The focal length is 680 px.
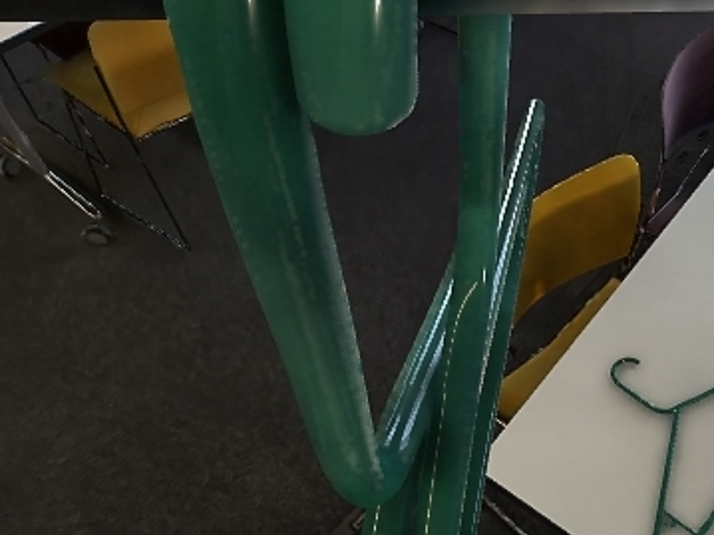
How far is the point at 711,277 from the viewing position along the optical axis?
41.53 inches

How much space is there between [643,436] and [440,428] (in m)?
0.89

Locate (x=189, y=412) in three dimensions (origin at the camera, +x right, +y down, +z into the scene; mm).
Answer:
(-435, 399, 1871)

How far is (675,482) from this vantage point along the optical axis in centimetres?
84.3

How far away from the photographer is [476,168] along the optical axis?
0.363 feet

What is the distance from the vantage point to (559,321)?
191.2cm

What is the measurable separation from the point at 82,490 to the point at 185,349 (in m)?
0.45

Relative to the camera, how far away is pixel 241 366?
76.68 inches

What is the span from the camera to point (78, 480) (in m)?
1.78

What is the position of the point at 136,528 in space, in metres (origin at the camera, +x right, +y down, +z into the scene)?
(-0.523, 0.638, 1.678)

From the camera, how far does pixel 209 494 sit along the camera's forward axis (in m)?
1.71

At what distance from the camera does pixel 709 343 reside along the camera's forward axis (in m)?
0.97

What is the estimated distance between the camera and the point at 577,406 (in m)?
0.94

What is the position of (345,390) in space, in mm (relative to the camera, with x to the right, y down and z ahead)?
(-1, 12, 66)
